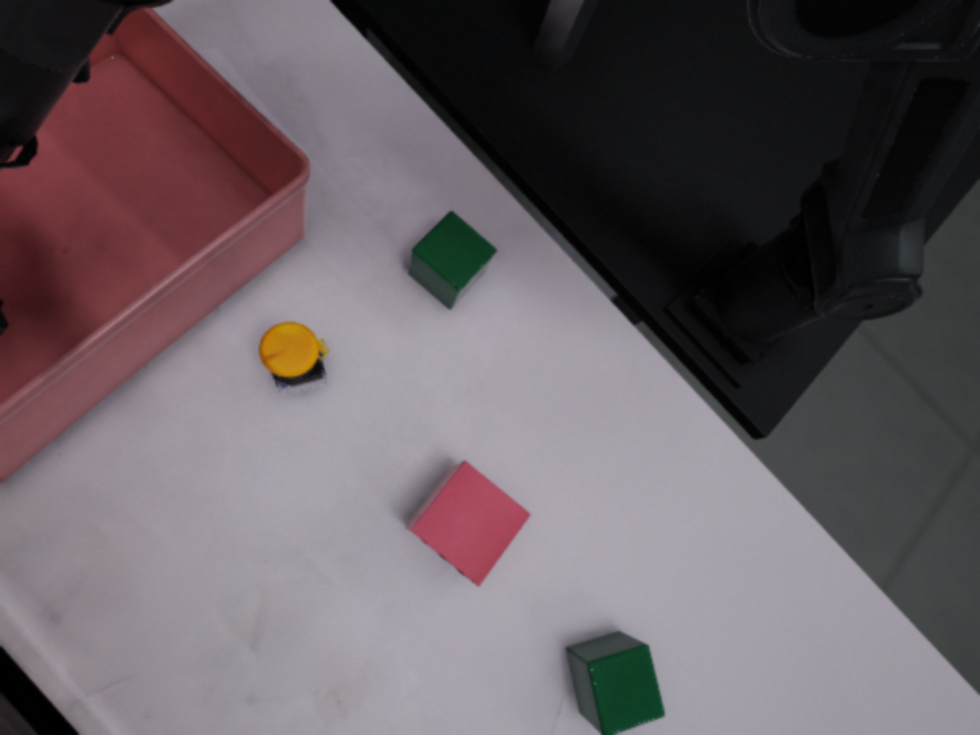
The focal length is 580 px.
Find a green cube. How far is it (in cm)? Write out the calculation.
Location: (443, 256)
Edges: (424, 287), (475, 231)
Size in pixels = sqrt((475 - 424)^2 + (287 - 231)^2) = 76 px
Physical size: about 6.4 cm
Depth = focal length * physical size / size in pixels = 580 * 6.4 / 76 = 48.8 cm
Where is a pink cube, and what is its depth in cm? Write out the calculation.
Location: (469, 527)
Edges: (441, 557), (497, 487)
Size in pixels = sqrt((497 - 441)^2 + (557 - 487)^2) = 90 px
Physical size: about 6.0 cm
Depth = focal length * physical size / size in pixels = 580 * 6.0 / 90 = 38.7 cm
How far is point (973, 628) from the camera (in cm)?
137.5
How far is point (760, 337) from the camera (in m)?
0.50
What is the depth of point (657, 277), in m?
0.54
